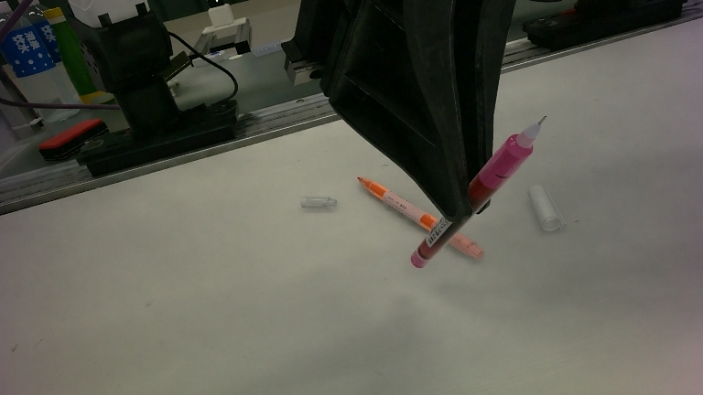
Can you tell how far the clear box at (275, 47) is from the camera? 0.910 meters.
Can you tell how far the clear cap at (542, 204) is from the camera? 0.288 meters.
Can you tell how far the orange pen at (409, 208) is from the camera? 0.319 meters.
